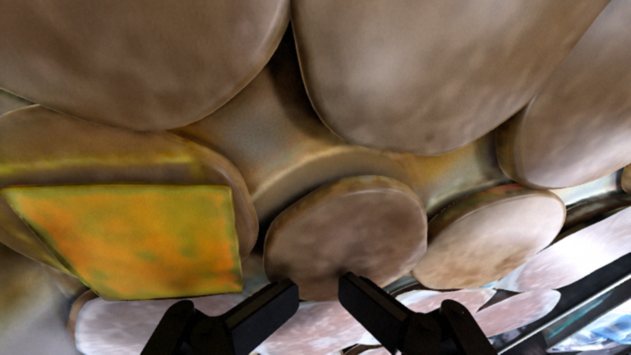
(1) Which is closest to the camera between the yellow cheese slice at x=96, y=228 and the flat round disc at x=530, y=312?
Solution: yellow cheese slice
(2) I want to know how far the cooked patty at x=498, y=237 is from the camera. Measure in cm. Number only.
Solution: 12.7
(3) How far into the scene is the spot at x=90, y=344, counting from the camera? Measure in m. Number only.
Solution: 0.129
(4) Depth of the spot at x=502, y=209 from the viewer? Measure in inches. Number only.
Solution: 4.4
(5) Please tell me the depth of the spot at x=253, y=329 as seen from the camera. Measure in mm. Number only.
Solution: 95
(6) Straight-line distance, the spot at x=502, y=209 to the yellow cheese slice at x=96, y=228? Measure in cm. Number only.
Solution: 19.5
